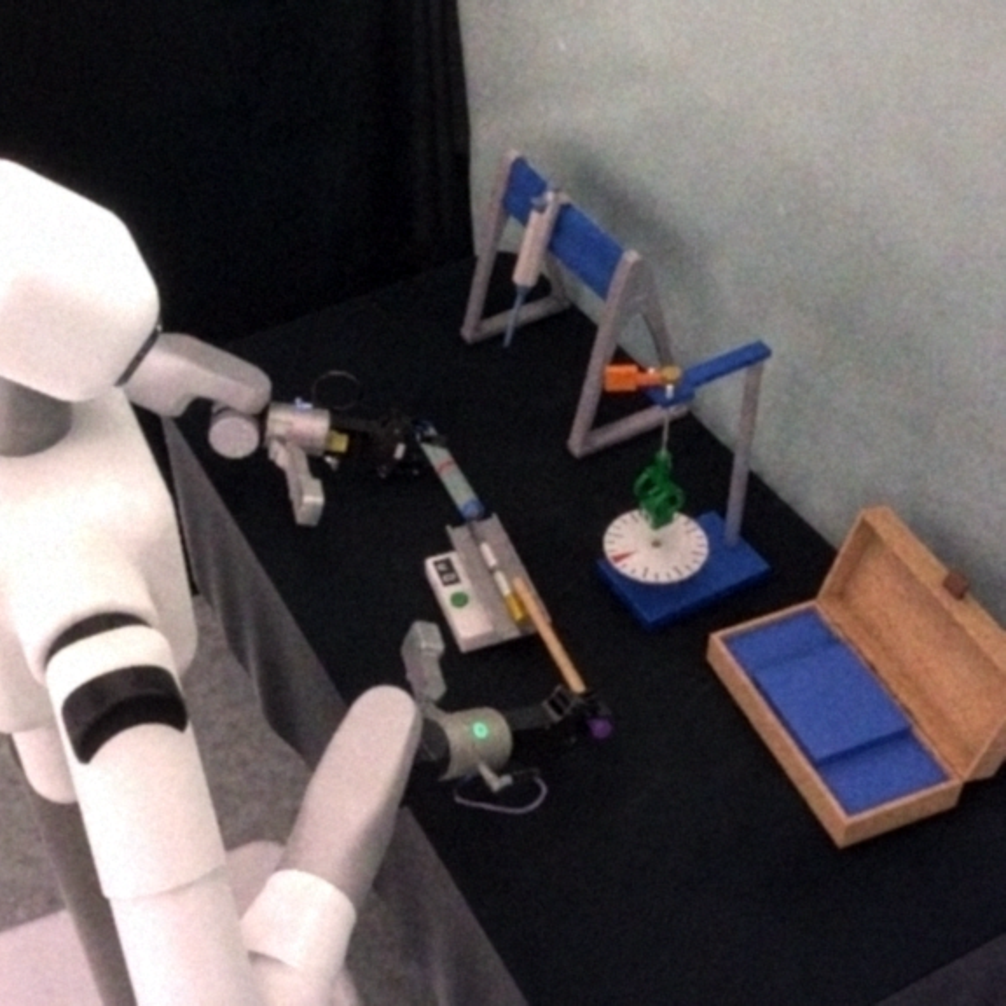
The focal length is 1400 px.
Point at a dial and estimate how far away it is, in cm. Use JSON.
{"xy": [620, 547], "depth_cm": 156.0}
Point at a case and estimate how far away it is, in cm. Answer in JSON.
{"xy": [907, 638], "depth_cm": 143.5}
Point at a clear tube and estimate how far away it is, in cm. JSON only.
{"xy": [456, 488], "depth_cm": 167.7}
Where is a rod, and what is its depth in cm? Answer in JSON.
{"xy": [577, 687], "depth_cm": 141.4}
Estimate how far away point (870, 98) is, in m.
1.31
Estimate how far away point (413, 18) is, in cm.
201.4
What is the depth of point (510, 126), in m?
2.00
